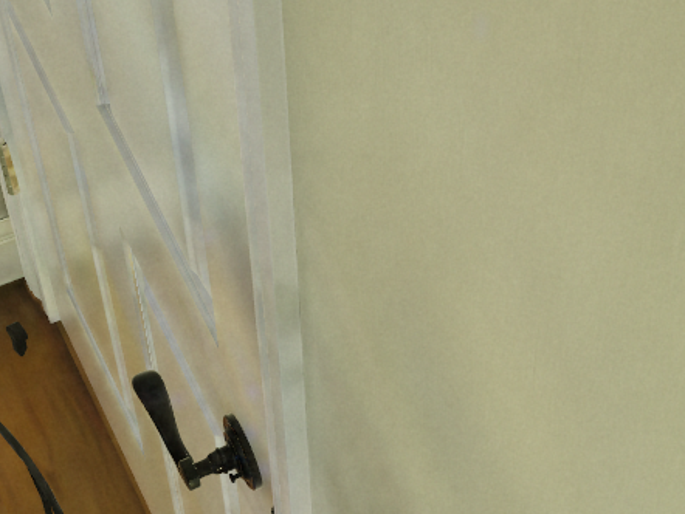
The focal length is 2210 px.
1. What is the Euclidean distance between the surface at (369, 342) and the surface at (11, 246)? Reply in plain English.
Taking depth into account, the surface at (369, 342) and the surface at (11, 246) are 1.7 meters apart.
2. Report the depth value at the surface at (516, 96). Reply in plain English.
By my estimate, the surface at (516, 96) is 0.8 meters from the camera.
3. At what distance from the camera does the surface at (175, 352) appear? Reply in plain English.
Along the camera's viewing axis, the surface at (175, 352) is 1.9 meters out.
